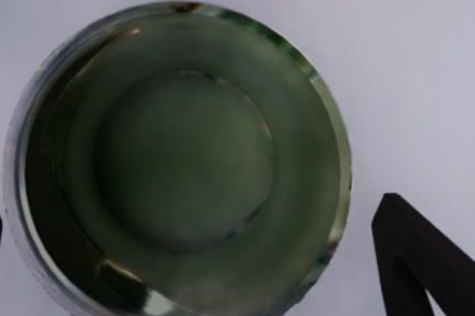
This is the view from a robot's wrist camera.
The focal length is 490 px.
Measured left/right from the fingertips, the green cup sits 1.1 centimeters left.
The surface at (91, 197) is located 5.0 centimeters from the end effector's fingertips.
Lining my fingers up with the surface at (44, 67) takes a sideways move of 3.0 centimeters left.
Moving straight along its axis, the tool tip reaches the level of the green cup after 4.2 centimeters.
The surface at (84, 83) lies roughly 4.3 centimeters from the fingertips.
